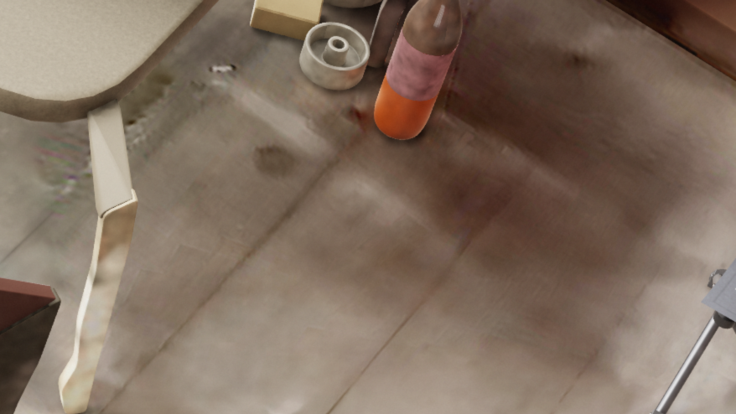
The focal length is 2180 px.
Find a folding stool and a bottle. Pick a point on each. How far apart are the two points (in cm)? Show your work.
Folding stool: at (724, 308), depth ~ 222.0 cm
Bottle: at (437, 18), depth ~ 243.5 cm
Difference in the image plane ~ 43.8 cm
Depth difference = 243.5 - 222.0 = 21.5 cm
Straight-line distance = sqrt(difference in the image plane**2 + depth difference**2) = sqrt(43.8**2 + 21.5**2) = 48.8 cm
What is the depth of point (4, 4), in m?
2.07
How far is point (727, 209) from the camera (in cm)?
264.7
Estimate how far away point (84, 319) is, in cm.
212.2
